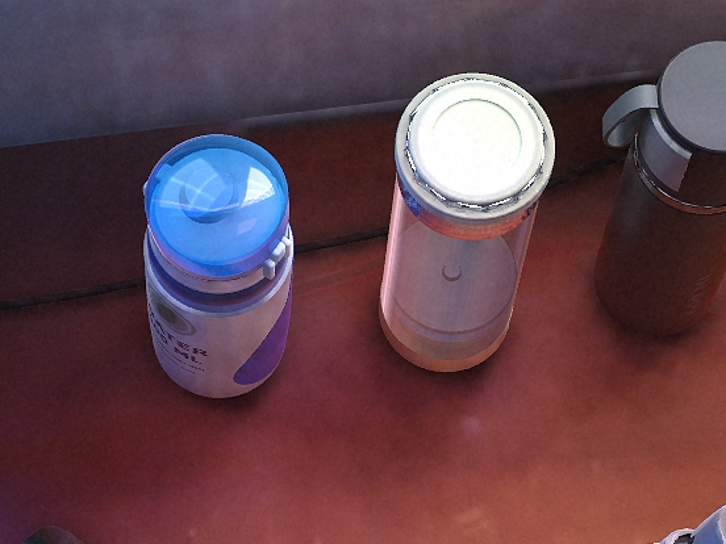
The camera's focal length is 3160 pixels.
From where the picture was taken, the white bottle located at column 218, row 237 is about 142 centimeters away.
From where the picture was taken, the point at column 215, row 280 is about 145 centimeters away.
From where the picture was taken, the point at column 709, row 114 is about 142 centimeters away.
